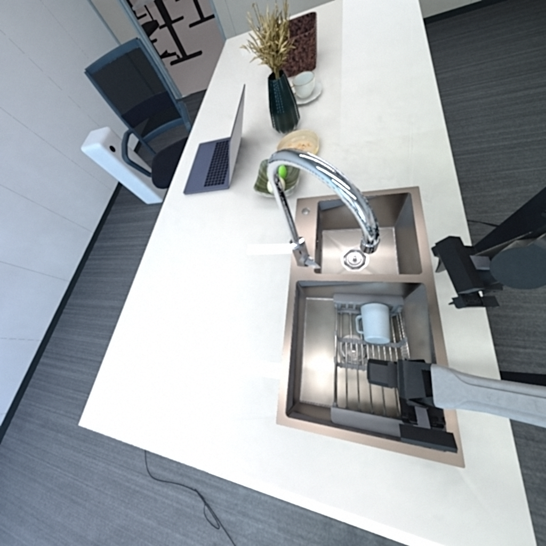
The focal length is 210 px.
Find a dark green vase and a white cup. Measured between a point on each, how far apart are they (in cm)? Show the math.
Dark green vase: at (283, 107), depth ~ 86.0 cm
White cup: at (302, 83), depth ~ 102.7 cm
Offset in the image plane ~ 27.1 cm
Depth offset = 102.7 - 86.0 = 16.7 cm
Distance = sqrt(offset in the image plane**2 + depth offset**2) = sqrt(27.1**2 + 16.7**2) = 31.8 cm
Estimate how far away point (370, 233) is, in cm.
26.7
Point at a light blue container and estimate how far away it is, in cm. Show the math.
Pixel: (371, 323)
Edges: (372, 303), (372, 343)
Size in the image = 343 - 303 = 40 px
Real size ~ 13.3 cm
Distance = focal length * real size / size in the image = 210 * 13.3 / 40 = 69.8 cm
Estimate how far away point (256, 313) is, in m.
0.69
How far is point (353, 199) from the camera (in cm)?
24.3
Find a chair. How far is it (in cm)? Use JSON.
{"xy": [167, 183], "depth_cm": 168.9}
